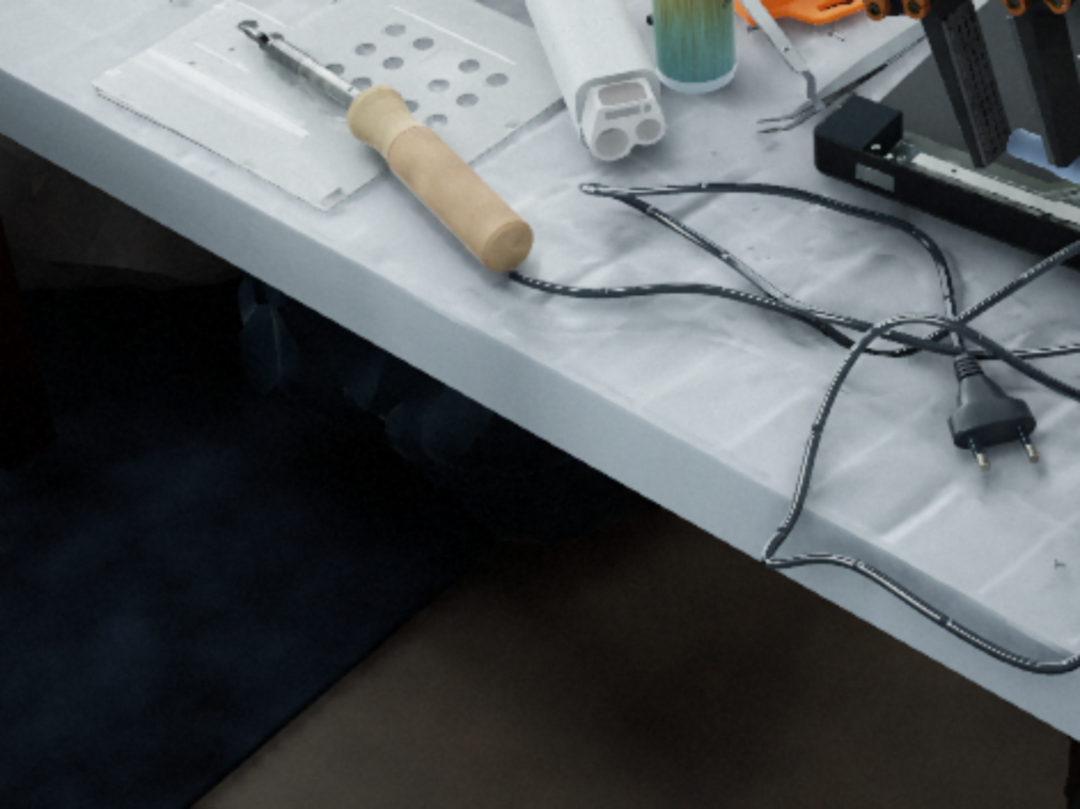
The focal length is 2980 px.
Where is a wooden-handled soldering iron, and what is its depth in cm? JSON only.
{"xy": [381, 120], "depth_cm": 125.6}
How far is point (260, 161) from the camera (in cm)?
127.7
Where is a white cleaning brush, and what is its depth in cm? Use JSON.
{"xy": [592, 30], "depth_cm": 127.6}
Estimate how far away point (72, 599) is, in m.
2.126
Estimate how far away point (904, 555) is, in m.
1.076
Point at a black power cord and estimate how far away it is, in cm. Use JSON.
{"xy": [1003, 422], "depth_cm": 111.0}
